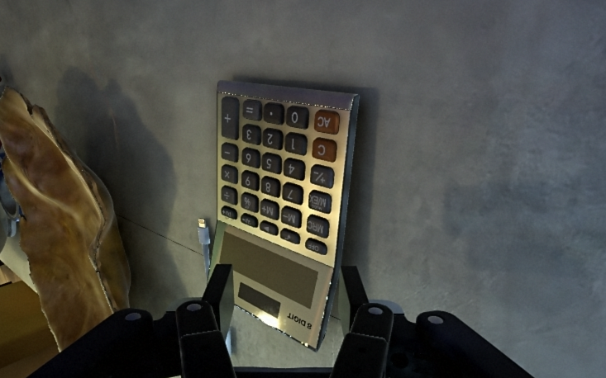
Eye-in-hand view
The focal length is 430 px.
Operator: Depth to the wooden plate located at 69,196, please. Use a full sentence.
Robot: In this image, the depth of the wooden plate located at 69,196 is roughly 0.437 m.
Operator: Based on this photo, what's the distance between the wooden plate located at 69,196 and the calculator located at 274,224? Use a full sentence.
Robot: In the real scene, the wooden plate located at 69,196 and the calculator located at 274,224 are separated by 0.294 m, point to point.
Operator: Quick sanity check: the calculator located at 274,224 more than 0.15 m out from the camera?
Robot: yes
